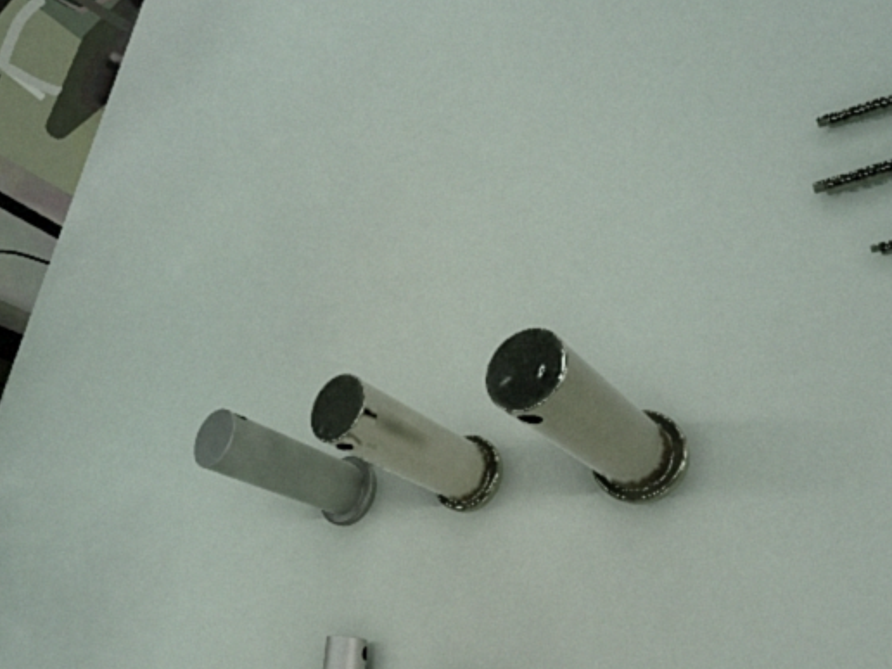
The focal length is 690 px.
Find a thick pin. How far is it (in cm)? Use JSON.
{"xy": [265, 464], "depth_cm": 21.9}
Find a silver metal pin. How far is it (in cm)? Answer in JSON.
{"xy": [374, 414], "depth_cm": 17.9}
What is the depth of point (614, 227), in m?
0.225
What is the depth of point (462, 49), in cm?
31.6
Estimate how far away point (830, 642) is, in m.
0.148
